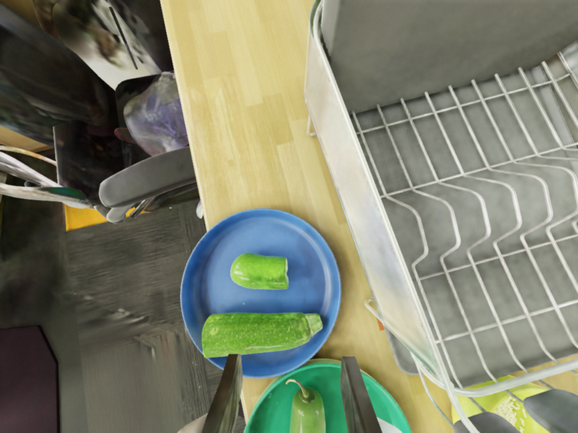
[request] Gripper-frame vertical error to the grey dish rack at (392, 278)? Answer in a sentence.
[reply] The up/down offset of the grey dish rack at (392, 278) from the tool axis, in gripper coordinates, is 3.5 cm up.
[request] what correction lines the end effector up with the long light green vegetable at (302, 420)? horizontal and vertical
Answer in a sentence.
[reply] I'd say 1.2 cm to the right and 12.8 cm down.
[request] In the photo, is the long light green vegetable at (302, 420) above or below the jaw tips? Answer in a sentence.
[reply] The long light green vegetable at (302, 420) appears below the jaw tips in the photo.
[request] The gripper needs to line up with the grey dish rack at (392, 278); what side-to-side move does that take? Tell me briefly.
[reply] Roughly 7.2 cm to the right.
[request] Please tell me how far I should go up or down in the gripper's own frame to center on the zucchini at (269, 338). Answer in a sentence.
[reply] In the gripper frame, the vertical correction needed to align with the zucchini at (269, 338) is 5.6 cm down.
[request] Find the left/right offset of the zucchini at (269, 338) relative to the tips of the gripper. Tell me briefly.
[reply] 2.1 cm to the left, roughly.
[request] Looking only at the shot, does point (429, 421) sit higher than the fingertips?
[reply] No.
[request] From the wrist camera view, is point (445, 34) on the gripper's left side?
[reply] No.
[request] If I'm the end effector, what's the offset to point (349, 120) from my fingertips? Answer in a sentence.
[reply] I'd say 4.1 cm to the right, 14.5 cm up and 5.1 cm forward.
